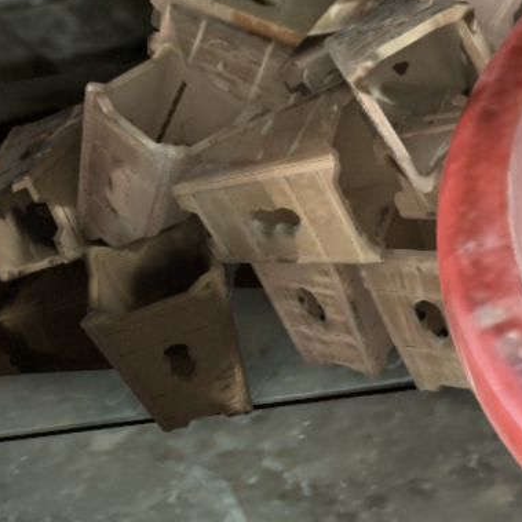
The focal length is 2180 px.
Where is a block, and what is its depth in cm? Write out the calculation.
Position in the image: (146, 322)
Edges: (140, 238), (183, 428)
Apparent size = √((183 − 140)² + (428 − 238)²) = 195 px
True size ≈ 13.2 cm
Depth = focal length × true size ÷ apparent size = 2180 × 13.2 ÷ 195 = 147.6 cm
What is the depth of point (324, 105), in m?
1.37
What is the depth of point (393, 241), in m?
1.42
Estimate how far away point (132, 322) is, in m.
1.40
